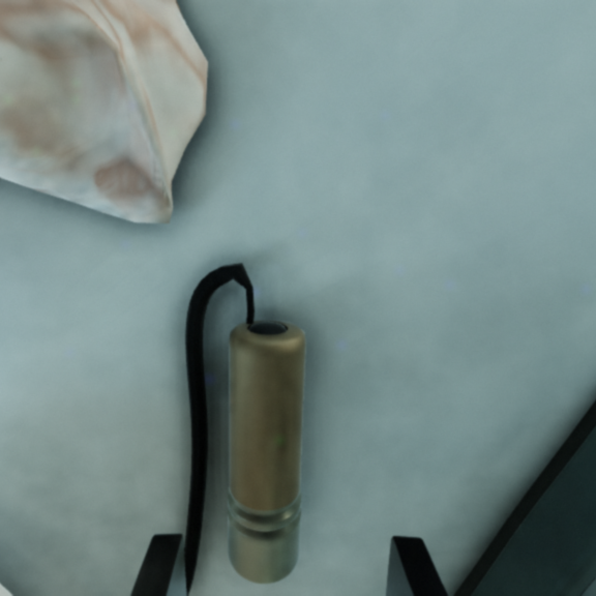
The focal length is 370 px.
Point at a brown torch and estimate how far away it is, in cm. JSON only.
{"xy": [255, 358], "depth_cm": 10.8}
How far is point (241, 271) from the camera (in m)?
0.117
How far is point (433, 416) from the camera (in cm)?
14.1
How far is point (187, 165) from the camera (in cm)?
11.9
